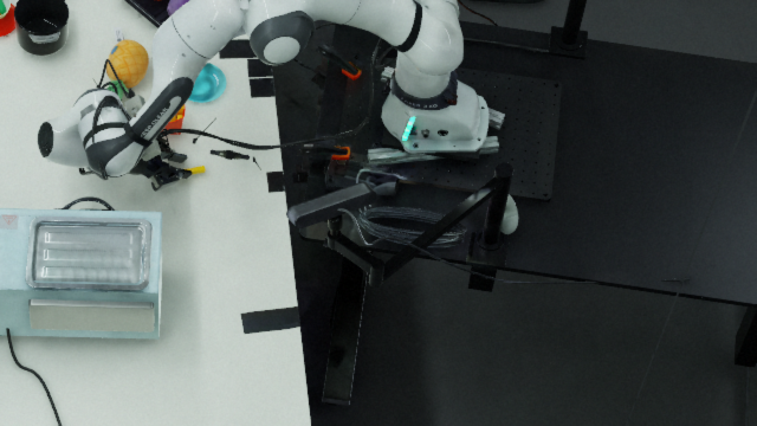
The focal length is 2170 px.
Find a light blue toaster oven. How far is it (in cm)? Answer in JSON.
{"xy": [120, 320], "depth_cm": 408.1}
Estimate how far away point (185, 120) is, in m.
4.493
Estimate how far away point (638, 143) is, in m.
4.543
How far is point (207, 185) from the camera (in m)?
4.410
